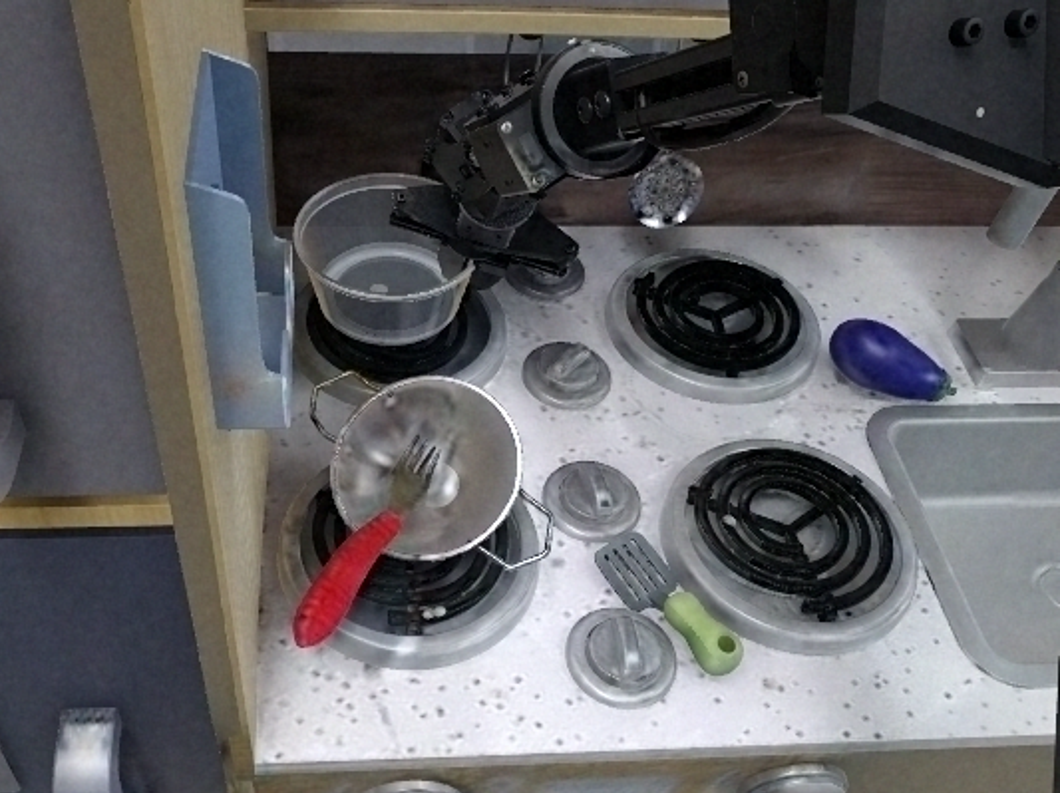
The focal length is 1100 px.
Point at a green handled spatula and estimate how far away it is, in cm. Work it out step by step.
Pixel: (699, 633)
Opposite edges: (608, 543), (729, 672)
Size in the image = √((729 − 608)² + (672 − 543)²) = 177 px
Physical size ≈ 8.9 cm
Distance = focal length × physical size ÷ size in the image = 1100 × 8.9 ÷ 177 = 55.3 cm
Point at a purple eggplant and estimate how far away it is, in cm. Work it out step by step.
Pixel: (909, 378)
Opposite edges: (831, 335), (952, 395)
Size in the image = √((952 − 831)² + (395 − 335)²) = 135 px
Physical size ≈ 8.1 cm
Distance = focal length × physical size ÷ size in the image = 1100 × 8.1 ÷ 135 = 66.0 cm
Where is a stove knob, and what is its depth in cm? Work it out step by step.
Pixel: (617, 636)
Opposite edges: (590, 636), (658, 670)
Size in the image = √((658 − 590)² + (670 − 636)²) = 76 px
Physical size ≈ 3.5 cm
Distance = focal length × physical size ÷ size in the image = 1100 × 3.5 ÷ 76 = 50.7 cm
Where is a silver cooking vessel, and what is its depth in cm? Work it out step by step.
Pixel: (476, 466)
Opposite edges: (426, 562), (437, 375)
Size in the image = √((437 − 426)² + (562 − 375)²) = 187 px
Physical size ≈ 9.7 cm
Distance = focal length × physical size ÷ size in the image = 1100 × 9.7 ÷ 187 = 57.1 cm
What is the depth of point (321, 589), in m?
0.504
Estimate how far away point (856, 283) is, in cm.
74.3
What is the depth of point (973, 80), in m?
0.193
